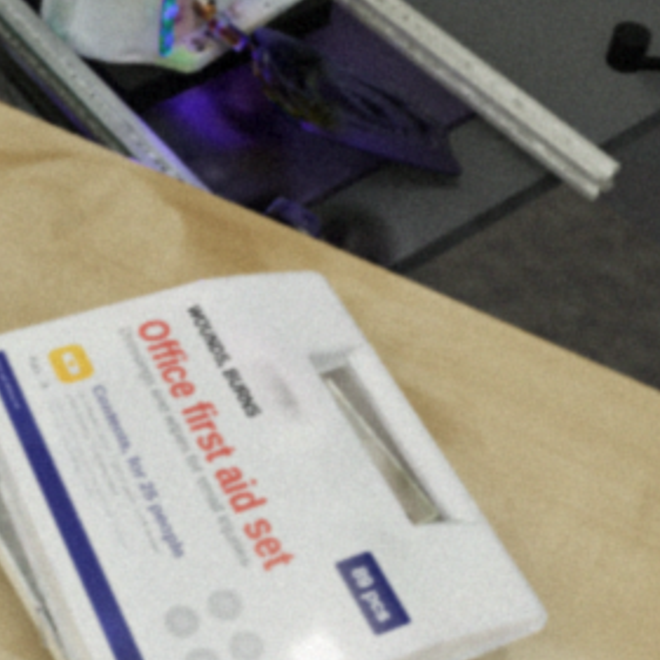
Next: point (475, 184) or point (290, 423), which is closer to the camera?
point (290, 423)

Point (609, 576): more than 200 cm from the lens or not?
no

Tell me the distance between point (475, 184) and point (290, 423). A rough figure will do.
about 47 cm

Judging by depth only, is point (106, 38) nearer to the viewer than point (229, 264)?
no

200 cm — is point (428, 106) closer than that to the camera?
yes

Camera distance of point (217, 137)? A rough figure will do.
about 105 cm

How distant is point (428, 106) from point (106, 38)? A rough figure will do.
about 26 cm

